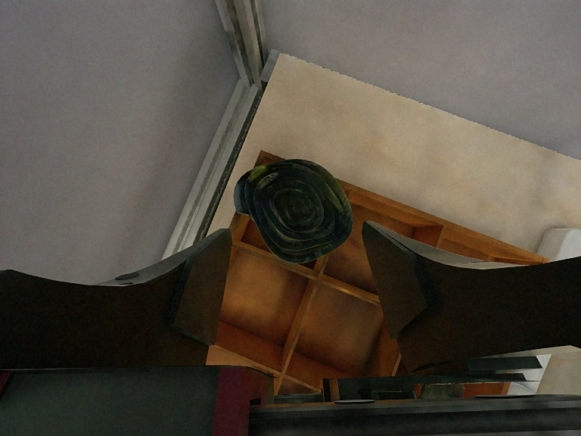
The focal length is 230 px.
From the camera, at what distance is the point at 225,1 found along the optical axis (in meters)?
0.197

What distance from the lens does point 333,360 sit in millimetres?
233

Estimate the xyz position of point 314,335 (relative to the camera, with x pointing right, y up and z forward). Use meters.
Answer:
(0.024, -0.119, 0.235)

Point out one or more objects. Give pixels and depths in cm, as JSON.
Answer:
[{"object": "dark green cloth roll", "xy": [269, 191], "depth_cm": 17.6}]

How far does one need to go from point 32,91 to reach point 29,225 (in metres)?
0.076

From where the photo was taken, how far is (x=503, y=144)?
25.2 cm

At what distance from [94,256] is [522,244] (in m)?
0.412

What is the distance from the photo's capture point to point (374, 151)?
0.254 meters

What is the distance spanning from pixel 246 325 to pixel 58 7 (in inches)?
10.07

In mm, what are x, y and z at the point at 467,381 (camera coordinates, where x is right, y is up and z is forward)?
(50, -46, 65)

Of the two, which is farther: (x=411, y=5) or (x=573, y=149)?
(x=573, y=149)

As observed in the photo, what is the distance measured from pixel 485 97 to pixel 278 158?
8.44 inches

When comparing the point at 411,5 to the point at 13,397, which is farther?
the point at 411,5

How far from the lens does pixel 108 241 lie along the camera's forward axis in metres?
0.202

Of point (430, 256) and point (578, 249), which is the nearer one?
point (430, 256)

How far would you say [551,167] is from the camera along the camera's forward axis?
0.250m

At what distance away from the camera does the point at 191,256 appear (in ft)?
0.317

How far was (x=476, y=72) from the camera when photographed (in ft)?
0.679
